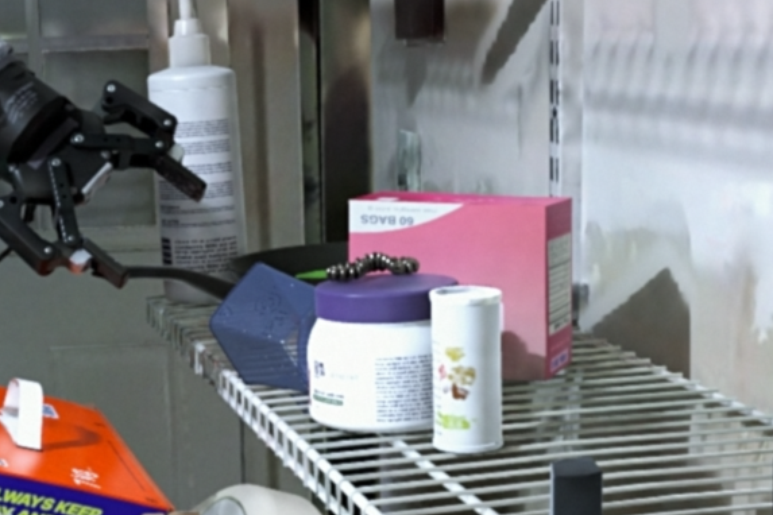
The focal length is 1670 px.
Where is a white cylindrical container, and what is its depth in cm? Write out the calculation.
Position in the image: (460, 329)
Opposite edges: (465, 306), (468, 452)
Apparent size = sqrt((468 - 465)**2 + (452 - 306)**2) = 146 px
Actual size ~ 8.6 cm
Depth = focal length * actual size / apparent size = 1670 * 8.6 / 146 = 98.4 cm
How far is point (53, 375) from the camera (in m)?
2.743
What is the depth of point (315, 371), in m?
1.035
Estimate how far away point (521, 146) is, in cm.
150.4
